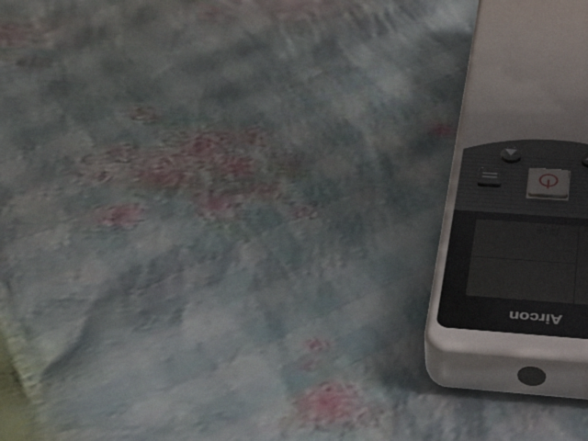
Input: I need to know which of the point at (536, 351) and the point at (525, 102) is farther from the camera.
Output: The point at (525, 102)
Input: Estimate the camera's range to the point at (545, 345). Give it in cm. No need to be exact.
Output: 37 cm
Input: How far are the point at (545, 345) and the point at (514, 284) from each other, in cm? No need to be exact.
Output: 2 cm
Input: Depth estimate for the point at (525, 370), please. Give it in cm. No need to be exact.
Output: 38 cm
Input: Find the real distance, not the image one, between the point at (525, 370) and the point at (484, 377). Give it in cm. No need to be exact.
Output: 1 cm
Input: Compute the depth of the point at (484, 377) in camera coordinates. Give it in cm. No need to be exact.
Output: 38 cm
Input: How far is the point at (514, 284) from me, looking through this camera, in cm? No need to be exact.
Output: 39 cm
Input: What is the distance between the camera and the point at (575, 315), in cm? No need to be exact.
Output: 38 cm
